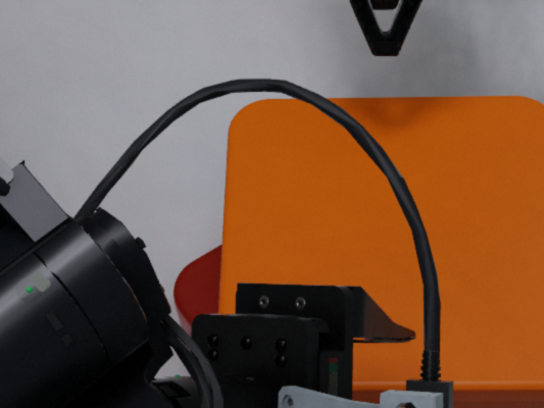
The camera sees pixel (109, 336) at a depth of 439 mm.
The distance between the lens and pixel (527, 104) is 777 mm.
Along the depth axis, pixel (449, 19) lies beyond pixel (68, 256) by 549 mm.
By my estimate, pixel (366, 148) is 529 mm from the camera.
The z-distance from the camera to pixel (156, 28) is 993 mm.
